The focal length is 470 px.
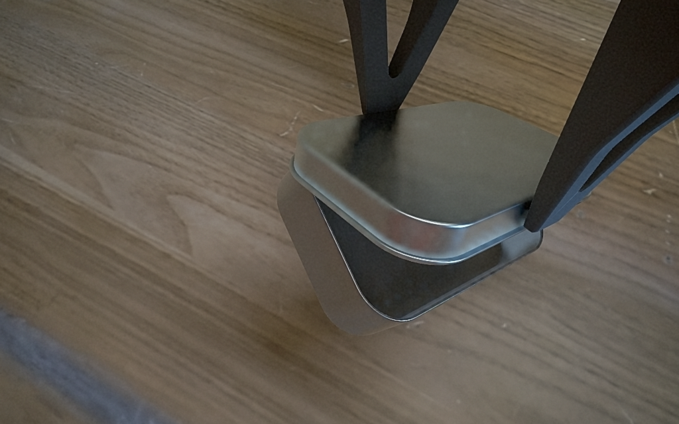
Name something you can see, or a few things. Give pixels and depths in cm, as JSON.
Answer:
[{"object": "tin", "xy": [353, 218], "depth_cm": 11.7}]

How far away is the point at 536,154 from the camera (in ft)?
0.488

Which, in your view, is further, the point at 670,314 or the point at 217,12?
the point at 217,12

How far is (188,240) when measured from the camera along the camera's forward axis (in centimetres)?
25.2

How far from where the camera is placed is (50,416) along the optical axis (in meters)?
0.221

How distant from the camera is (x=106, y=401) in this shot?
0.222 metres

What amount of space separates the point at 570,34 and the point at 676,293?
16.4 centimetres

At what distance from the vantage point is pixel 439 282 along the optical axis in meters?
0.168

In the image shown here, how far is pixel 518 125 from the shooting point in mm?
171

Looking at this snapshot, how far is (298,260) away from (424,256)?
0.466 feet

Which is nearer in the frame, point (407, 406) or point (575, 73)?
point (407, 406)

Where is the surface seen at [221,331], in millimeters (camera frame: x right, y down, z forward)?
(-59, 60, 232)

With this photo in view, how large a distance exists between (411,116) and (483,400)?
137 mm

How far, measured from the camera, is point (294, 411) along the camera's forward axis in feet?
0.707

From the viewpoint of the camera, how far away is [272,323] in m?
0.232

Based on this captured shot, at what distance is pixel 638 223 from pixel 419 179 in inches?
7.11

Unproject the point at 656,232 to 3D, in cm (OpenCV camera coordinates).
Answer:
(16.2, 1.1, 23.8)

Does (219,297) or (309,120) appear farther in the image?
(309,120)
